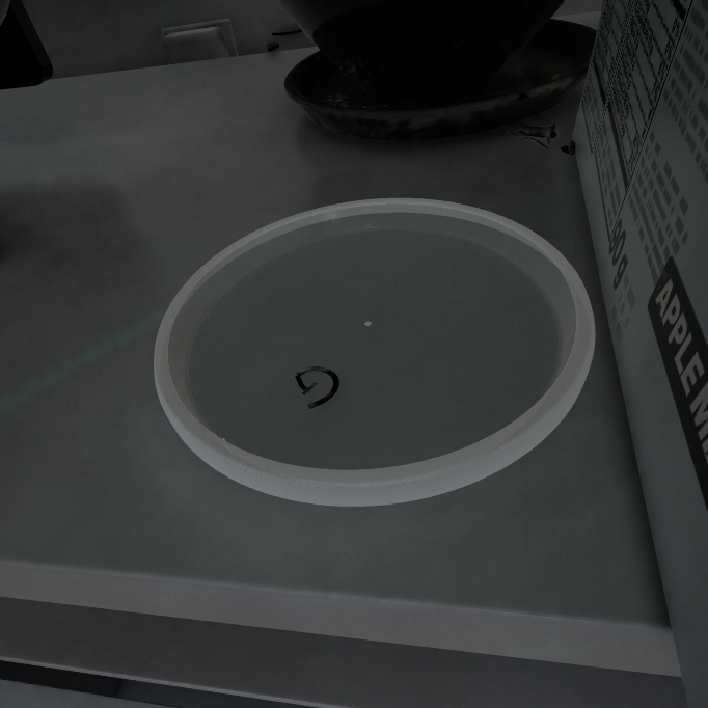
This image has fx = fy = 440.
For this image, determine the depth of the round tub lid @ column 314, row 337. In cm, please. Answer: ~12.9 cm
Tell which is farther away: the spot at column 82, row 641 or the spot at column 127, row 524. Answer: the spot at column 82, row 641
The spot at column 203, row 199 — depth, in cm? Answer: ~20.8 cm
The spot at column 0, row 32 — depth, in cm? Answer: ~25.7 cm
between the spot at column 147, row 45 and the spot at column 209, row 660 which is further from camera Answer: the spot at column 147, row 45
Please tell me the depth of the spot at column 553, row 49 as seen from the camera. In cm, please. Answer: ~29.1 cm
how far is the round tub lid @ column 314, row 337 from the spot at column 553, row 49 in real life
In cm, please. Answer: ~28.4 cm
